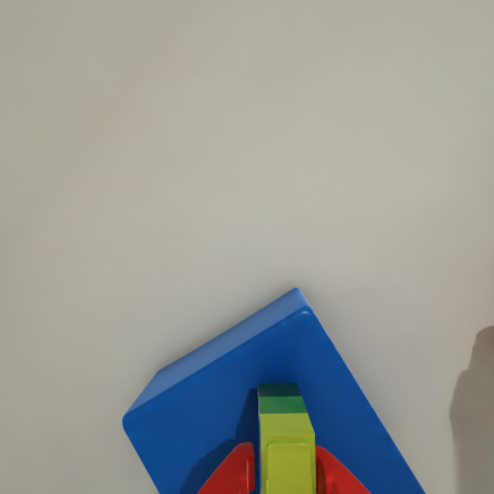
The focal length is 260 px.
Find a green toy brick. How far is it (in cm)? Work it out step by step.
Position in the image: (278, 457)
Endpoints: (258, 443), (314, 441)
Size in the image = √((314 - 258)² + (443 - 441)²) = 56 px
True size ≈ 1.6 cm
Distance = focal length · true size / size in the image = 260 · 1.6 / 56 = 7.4 cm
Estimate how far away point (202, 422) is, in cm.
12.2
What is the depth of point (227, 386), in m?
0.12
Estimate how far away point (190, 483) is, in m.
0.12
